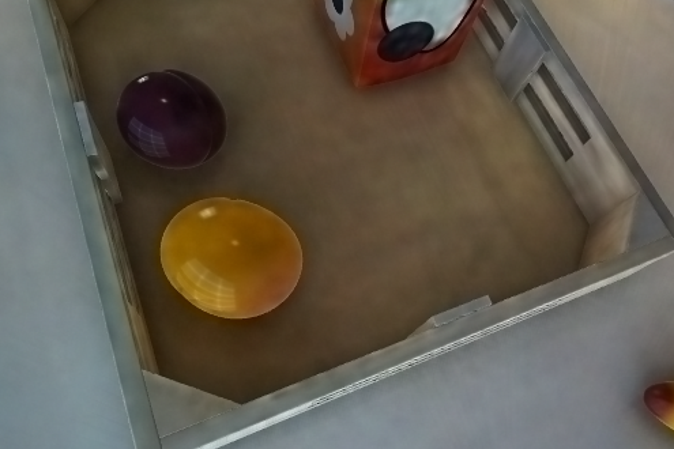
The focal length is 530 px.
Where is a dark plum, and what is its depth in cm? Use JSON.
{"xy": [183, 125], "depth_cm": 25.8}
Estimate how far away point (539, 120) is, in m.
0.349
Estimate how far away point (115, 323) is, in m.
0.211
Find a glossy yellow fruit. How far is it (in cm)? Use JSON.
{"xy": [245, 260], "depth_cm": 22.6}
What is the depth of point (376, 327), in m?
0.281
